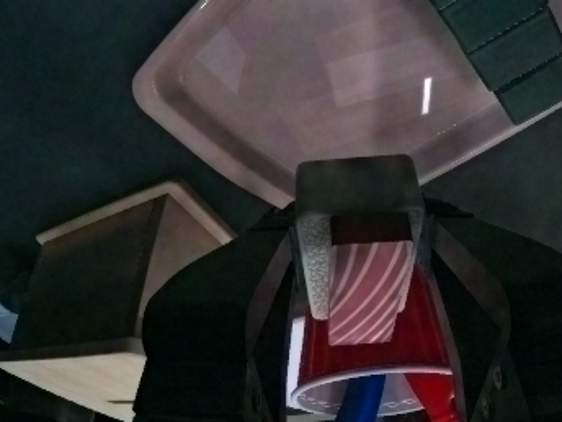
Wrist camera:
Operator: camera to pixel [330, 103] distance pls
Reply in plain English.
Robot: The camera is 20.5 centimeters from pixel [330, 103].
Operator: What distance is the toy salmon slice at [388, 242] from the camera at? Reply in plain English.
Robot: The toy salmon slice at [388, 242] sits about 11.9 centimeters away.
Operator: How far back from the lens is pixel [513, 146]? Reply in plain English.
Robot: That's 22.1 centimeters.
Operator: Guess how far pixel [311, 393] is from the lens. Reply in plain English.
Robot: Depth: 25.1 centimeters.
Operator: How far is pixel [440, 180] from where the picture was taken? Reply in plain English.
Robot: Around 24.7 centimeters.
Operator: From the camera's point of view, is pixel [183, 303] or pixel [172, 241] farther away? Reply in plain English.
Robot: Pixel [172, 241], it's more distant.
